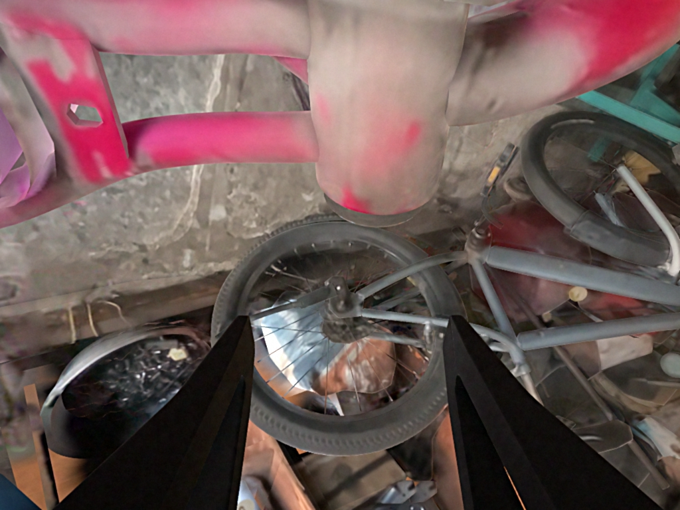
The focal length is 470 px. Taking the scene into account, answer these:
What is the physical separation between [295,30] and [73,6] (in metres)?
0.05

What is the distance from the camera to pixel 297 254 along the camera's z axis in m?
0.98

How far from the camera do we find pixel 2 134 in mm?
120

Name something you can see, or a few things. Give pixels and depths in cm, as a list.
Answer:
- grey bicycle [311,243]: 100.5 cm

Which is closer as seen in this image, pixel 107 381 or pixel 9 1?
pixel 9 1

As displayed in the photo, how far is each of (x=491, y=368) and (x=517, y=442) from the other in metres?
0.02

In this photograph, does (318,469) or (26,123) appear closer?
(26,123)

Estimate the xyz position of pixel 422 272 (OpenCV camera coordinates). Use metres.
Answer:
(0.169, 0.036, 0.956)

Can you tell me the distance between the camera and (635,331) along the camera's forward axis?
90.1 centimetres

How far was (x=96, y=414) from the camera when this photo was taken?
3.178ft

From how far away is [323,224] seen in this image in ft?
3.33

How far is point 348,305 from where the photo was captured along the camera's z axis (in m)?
0.84

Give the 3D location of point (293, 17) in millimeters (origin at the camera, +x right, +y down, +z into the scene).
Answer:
(-11, -55, 108)

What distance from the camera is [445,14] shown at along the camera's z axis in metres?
0.10

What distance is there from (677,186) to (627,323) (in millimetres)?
521

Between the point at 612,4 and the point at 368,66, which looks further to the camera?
the point at 612,4

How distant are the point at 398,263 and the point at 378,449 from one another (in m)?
0.37

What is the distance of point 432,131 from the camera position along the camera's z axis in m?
0.12
